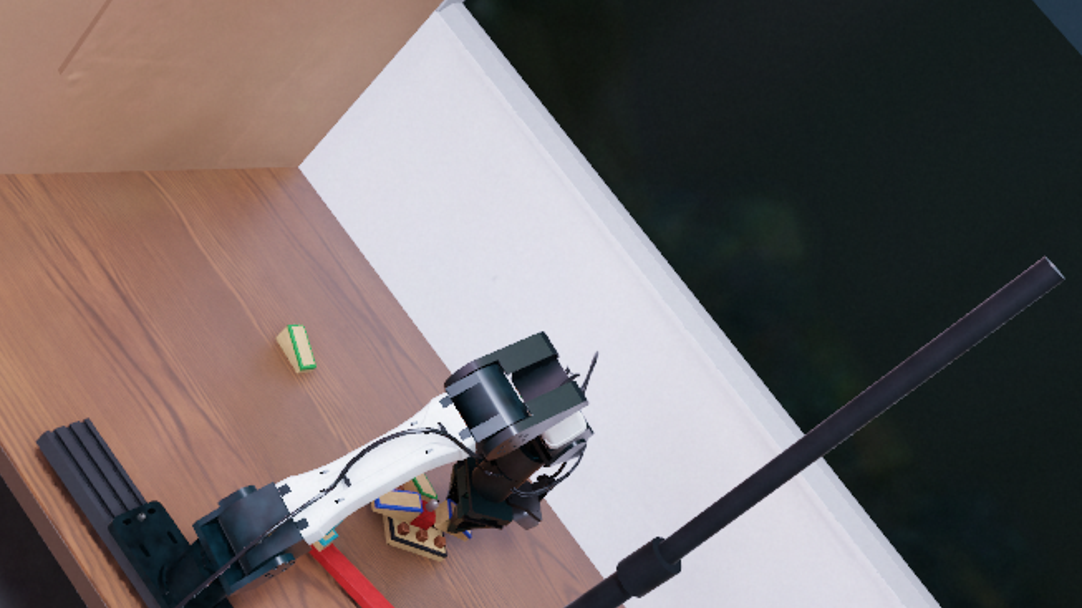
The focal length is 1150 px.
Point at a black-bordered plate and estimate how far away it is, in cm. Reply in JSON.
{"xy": [400, 529], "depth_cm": 152.7}
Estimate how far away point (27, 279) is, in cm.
136.2
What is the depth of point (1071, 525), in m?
1.573
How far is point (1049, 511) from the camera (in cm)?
158.2
